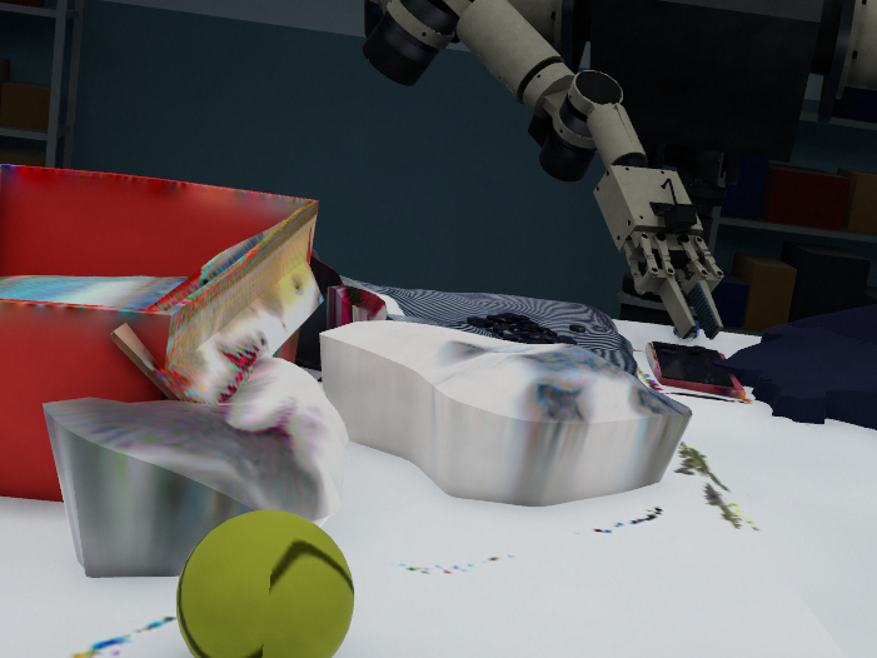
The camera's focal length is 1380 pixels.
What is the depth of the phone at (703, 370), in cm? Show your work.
Real size ≈ 7.8 cm
Opposite edges: (648, 360), (734, 376)
Apparent size = √((734 - 648)² + (376 - 360)²) = 87 px
Distance from the camera = focal length · real size / apparent size = 1380 · 7.8 / 87 = 123.7 cm
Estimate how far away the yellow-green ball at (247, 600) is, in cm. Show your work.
Real size ≈ 6.9 cm
Opposite edges: (176, 600), (354, 600)
Apparent size = 354 - 176 = 178 px
Distance from the camera = focal length · real size / apparent size = 1380 · 6.9 / 178 = 53.5 cm
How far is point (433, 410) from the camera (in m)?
0.825
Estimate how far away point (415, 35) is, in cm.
159.2
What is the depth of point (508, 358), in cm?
86.1
